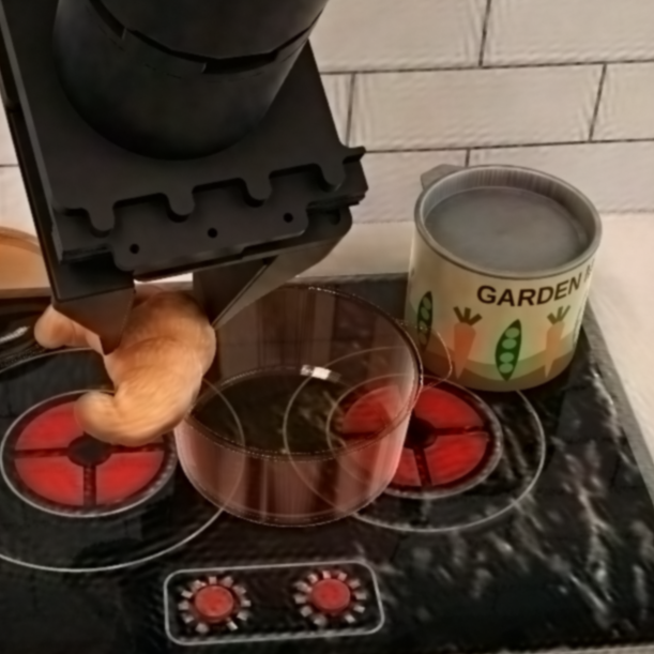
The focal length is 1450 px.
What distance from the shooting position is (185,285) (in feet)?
1.86

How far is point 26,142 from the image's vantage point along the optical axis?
36.9cm

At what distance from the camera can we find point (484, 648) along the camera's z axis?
44.4 cm

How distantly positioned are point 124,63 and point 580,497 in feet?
0.82

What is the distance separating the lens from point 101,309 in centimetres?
37.9

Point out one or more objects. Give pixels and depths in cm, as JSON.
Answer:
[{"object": "croissant", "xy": [153, 381], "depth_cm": 41.7}]

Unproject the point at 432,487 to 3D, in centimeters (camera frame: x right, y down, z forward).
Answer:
(3.6, 5.5, 49.4)

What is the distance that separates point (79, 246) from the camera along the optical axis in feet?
1.14

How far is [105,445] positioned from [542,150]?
0.730 feet

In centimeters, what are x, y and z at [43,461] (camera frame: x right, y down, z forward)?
(-9.8, 4.6, 49.3)

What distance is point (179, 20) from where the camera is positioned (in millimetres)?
287

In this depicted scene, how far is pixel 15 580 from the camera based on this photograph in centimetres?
45.4

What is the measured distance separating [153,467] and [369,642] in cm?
10.1

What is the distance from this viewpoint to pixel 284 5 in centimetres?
28.4

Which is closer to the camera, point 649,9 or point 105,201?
point 105,201
